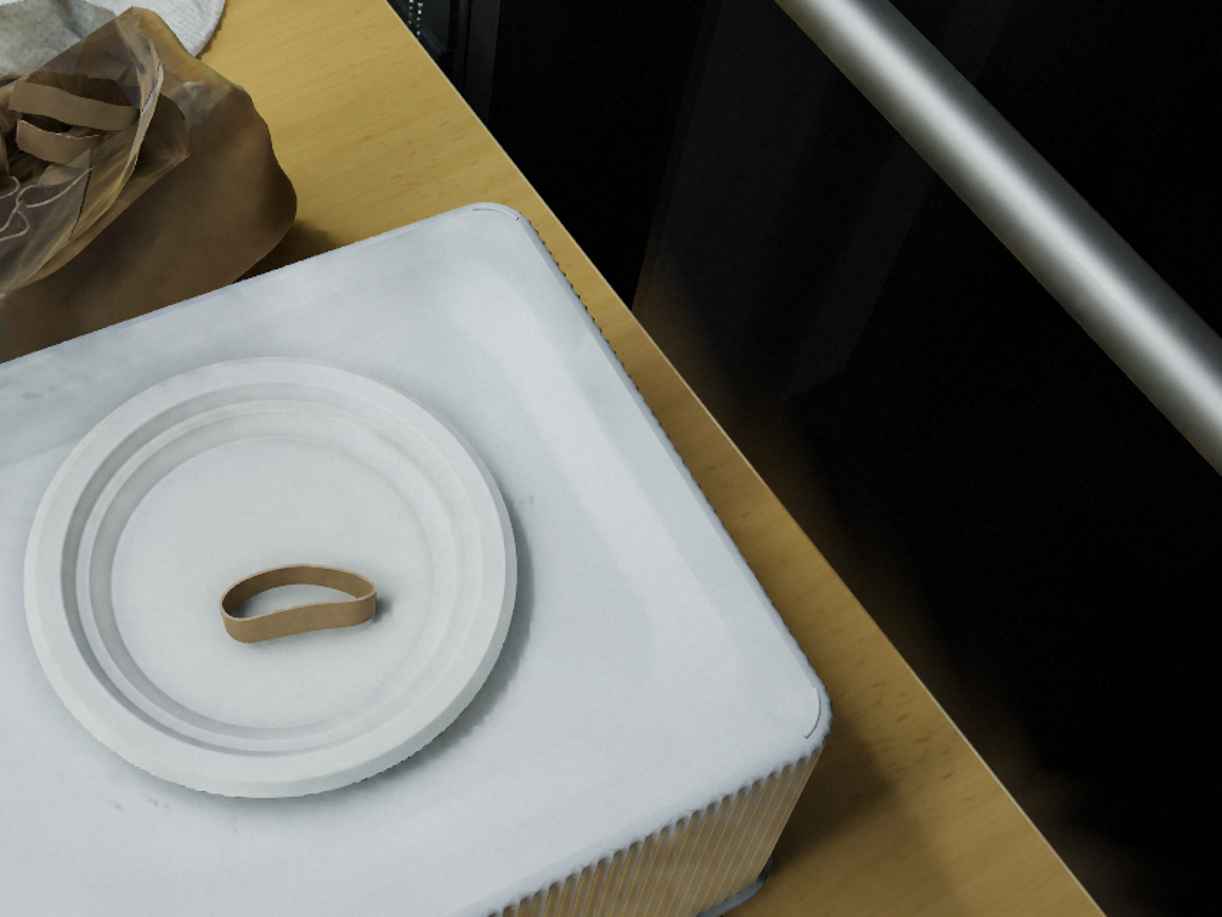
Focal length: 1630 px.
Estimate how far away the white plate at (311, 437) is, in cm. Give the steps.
True size ≈ 17.1 cm
Edge pixels: (24, 577), (516, 577)
Apparent size = 516 - 24 = 492 px
Distance from the camera = focal length · true size / apparent size = 1630 · 17.1 / 492 = 56.7 cm
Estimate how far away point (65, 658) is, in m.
0.551
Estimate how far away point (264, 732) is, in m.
0.554
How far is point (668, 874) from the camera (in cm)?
60.3
